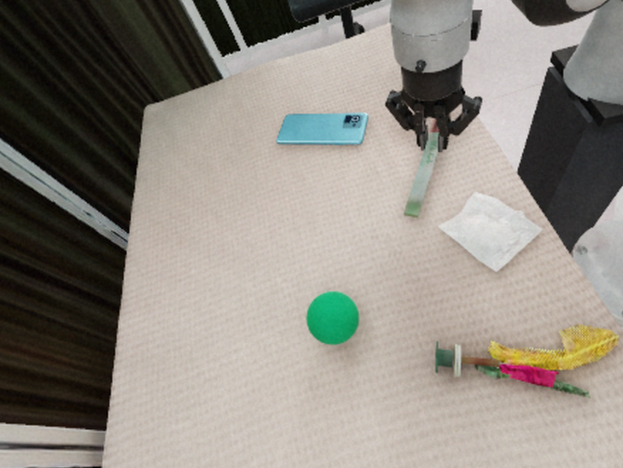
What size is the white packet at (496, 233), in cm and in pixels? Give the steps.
Physical size ~ 9.2 cm
Edge pixels: (465, 206), (517, 251)
Size in pixels = sqrt((517 - 465)**2 + (251 - 206)**2) = 69 px
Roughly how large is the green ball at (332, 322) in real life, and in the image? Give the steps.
Physical size ~ 6.2 cm
Edge pixels: (332, 291), (332, 345)
Size in pixels = 345 - 291 = 54 px
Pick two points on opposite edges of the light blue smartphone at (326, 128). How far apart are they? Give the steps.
Physical size ~ 16.1 cm
Edge pixels: (280, 128), (365, 128)
Size in pixels = 365 - 280 = 85 px
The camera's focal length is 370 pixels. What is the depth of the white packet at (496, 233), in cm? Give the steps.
Depth = focal length * physical size / size in pixels = 370 * 9.2 / 69 = 49.3 cm
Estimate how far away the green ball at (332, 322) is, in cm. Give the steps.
Depth = focal length * physical size / size in pixels = 370 * 6.2 / 54 = 42.5 cm
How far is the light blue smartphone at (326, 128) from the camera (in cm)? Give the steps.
Depth = focal length * physical size / size in pixels = 370 * 16.1 / 85 = 70.1 cm
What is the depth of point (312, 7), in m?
1.347
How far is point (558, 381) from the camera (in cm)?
39.1
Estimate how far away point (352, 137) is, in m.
0.639
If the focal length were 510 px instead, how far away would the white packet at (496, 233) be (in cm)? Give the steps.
Depth = focal length * physical size / size in pixels = 510 * 9.2 / 69 = 68.0 cm
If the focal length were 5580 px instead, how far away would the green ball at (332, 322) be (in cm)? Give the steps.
Depth = focal length * physical size / size in pixels = 5580 * 6.2 / 54 = 640.7 cm
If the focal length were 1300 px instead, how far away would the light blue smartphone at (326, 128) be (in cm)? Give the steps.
Depth = focal length * physical size / size in pixels = 1300 * 16.1 / 85 = 246.2 cm
